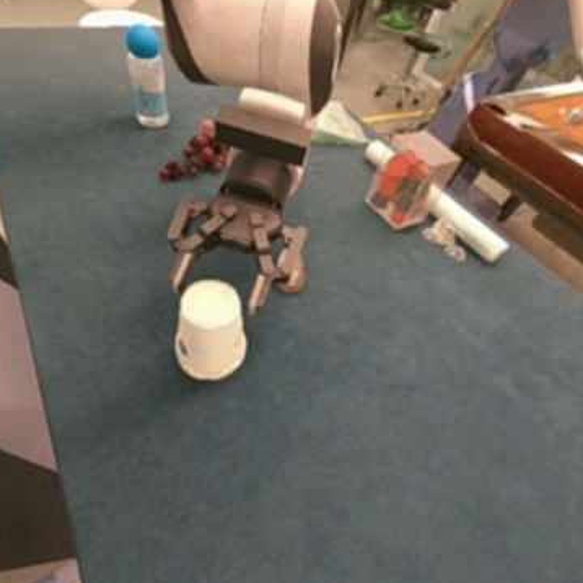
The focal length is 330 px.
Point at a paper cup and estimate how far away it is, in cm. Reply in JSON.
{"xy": [212, 339], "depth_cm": 30.0}
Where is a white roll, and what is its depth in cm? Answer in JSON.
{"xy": [476, 235], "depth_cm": 52.7}
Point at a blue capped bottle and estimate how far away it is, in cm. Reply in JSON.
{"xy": [144, 85], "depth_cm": 55.8}
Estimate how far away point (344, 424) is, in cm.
34.8
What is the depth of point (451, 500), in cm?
32.0
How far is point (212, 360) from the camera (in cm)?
32.6
